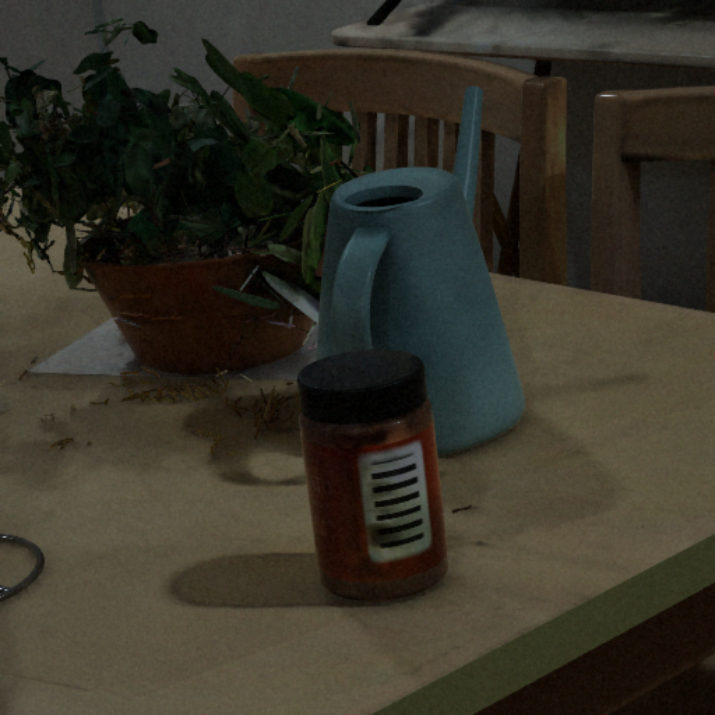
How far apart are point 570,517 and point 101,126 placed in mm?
490

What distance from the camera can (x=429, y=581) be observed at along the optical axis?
1264mm

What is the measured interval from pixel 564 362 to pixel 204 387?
26.8 cm

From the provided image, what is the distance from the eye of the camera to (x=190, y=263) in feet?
5.314

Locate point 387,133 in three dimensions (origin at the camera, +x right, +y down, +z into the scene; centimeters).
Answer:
(3.1, -23.1, 231.2)

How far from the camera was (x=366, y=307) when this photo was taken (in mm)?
1401

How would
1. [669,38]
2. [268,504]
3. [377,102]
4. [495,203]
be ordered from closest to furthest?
[268,504] → [377,102] → [669,38] → [495,203]

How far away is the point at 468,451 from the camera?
1.474m

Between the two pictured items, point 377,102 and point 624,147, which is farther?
point 377,102

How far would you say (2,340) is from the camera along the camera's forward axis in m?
1.846

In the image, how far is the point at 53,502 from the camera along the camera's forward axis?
1.473 m

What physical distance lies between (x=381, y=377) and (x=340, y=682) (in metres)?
0.172

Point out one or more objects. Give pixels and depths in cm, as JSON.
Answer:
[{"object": "red jar", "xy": [405, 527], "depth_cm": 124.6}, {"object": "paper towel holder", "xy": [9, 592], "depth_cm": 132.6}, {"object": "blue watering can", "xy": [407, 249], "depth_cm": 144.7}, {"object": "green plant", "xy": [257, 291], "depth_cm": 164.6}]

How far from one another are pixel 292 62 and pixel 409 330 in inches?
38.31

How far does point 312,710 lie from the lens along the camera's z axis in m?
1.145

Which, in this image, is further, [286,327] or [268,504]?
[286,327]

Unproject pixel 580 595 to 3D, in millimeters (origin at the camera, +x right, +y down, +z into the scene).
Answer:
(123, 132, 1240)

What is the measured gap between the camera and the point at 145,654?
1.232 metres
